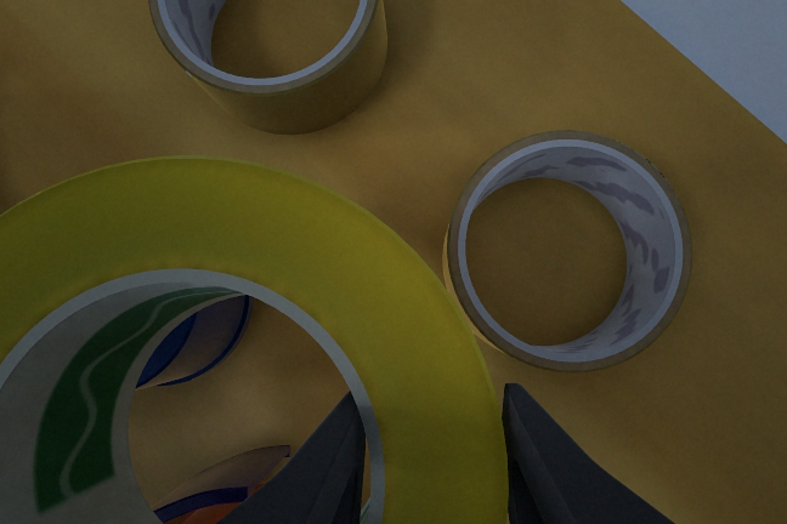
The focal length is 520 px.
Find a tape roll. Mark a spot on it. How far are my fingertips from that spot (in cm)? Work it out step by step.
Where the fingertips would meet: at (432, 410), depth ≈ 11.1 cm
Tape roll: at (640, 218), depth ≈ 21.2 cm
Forward = object depth - fingertip depth = 21.2 - 11.1 = 10.1 cm
Right of the fingertips ≈ 8.8 cm
Down from the fingertips ≈ -5.0 cm
Distance = √(forward² + right² + down²) = √(10.1² + 8.8² + (-5.0)²) = 14.3 cm
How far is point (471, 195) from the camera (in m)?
0.19
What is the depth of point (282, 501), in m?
0.07
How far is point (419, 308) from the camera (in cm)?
10.1
